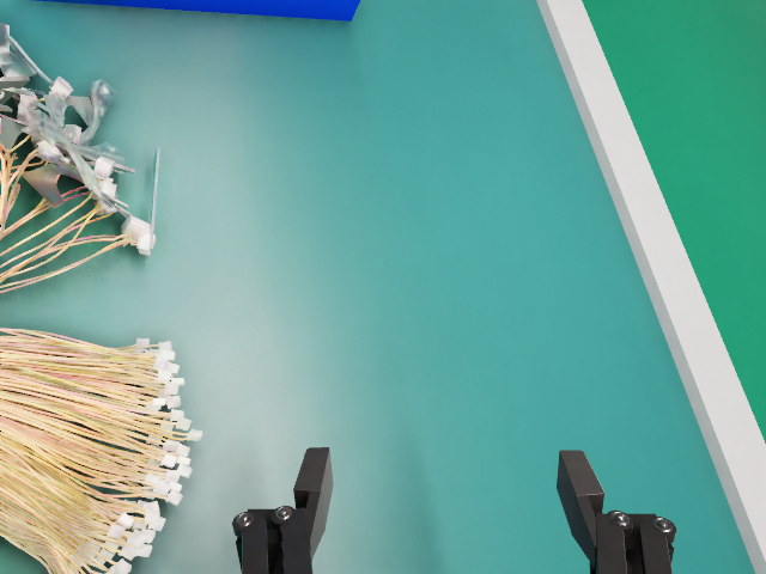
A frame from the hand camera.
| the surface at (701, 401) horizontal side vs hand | right |
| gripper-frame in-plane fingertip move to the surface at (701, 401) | right: 163 mm; down: 68 mm |
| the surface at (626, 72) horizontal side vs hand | right |
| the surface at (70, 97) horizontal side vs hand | left |
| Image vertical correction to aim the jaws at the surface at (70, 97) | up |
